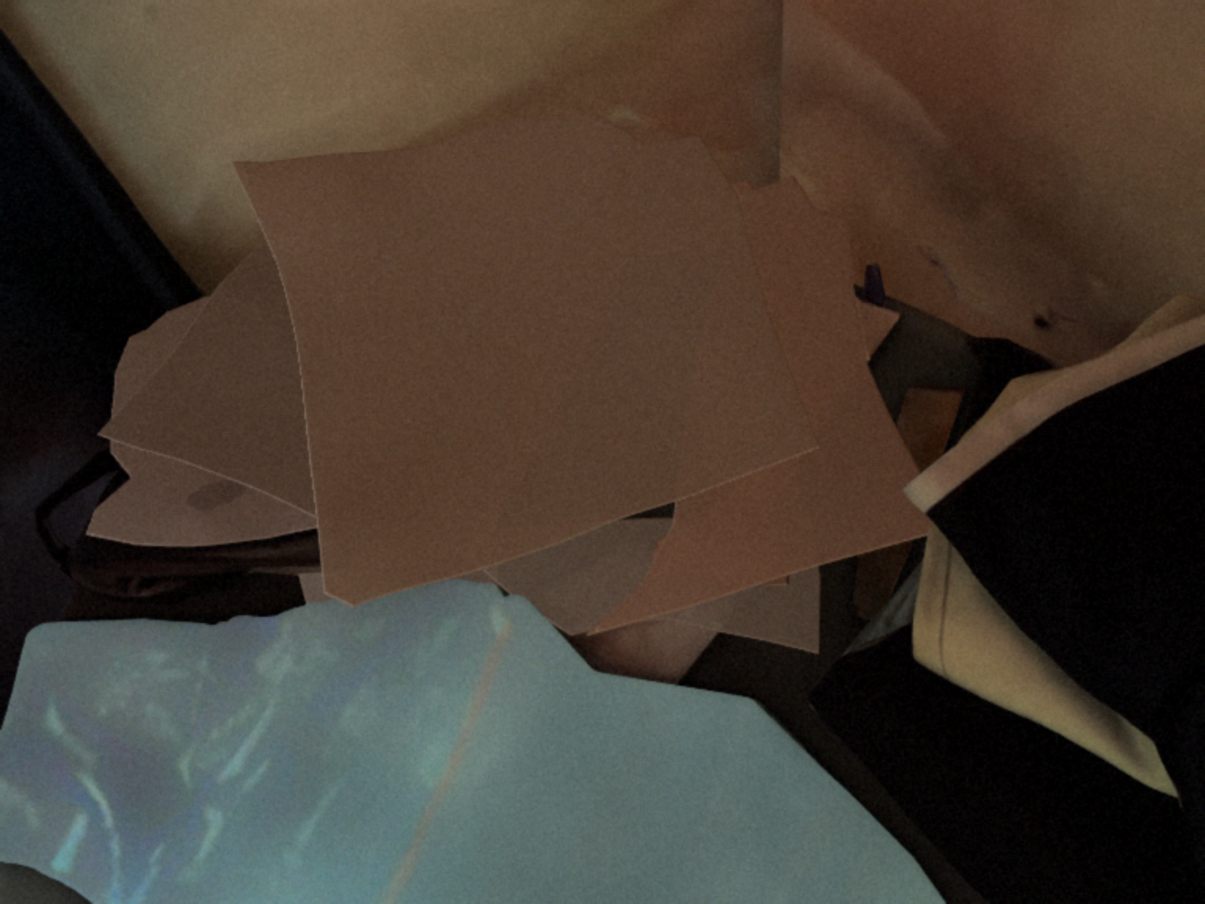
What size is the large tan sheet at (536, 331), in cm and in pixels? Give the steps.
Real span ≈ 28.3 cm
Opposite edges: (301, 382), (760, 283)
Span in the image = √((760 − 301)² + (382 − 283)²) = 470 px
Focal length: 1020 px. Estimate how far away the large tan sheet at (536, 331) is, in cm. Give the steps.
Distance from the camera = focal length × real span ÷ span in the image = 1020 × 28.3 ÷ 470 = 61.4 cm
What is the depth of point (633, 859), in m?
0.51
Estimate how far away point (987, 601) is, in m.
0.44
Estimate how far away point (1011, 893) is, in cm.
42.7
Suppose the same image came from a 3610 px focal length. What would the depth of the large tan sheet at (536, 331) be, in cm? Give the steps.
Distance from the camera = focal length × real span ÷ span in the image = 3610 × 28.3 ÷ 470 = 217.4 cm
